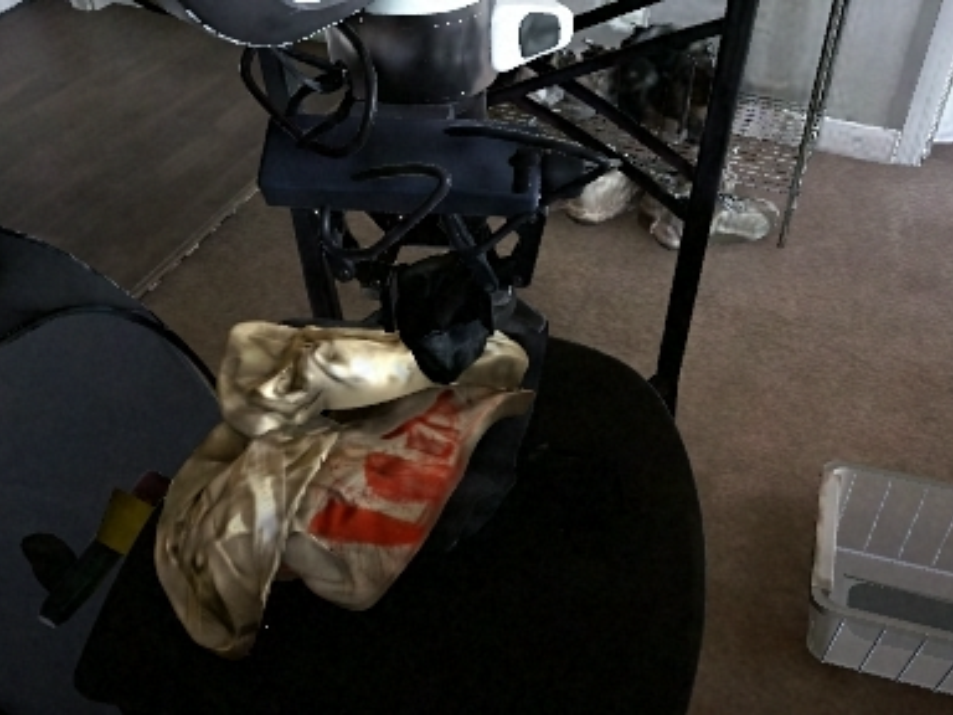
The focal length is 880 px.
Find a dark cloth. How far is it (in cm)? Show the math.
Location: (485, 482)
Edges: (464, 475), (505, 498)
Apparent span = sqrt((505 - 464)**2 + (498 - 475)**2) = 47 px
Physical span ~ 3.8 cm
Distance = focal length * physical span / apparent span = 880 * 3.8 / 47 = 71.1 cm
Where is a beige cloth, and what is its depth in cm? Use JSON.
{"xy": [217, 577], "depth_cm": 60.9}
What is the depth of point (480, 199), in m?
0.399
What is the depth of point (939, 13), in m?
1.864
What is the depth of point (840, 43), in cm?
191.4
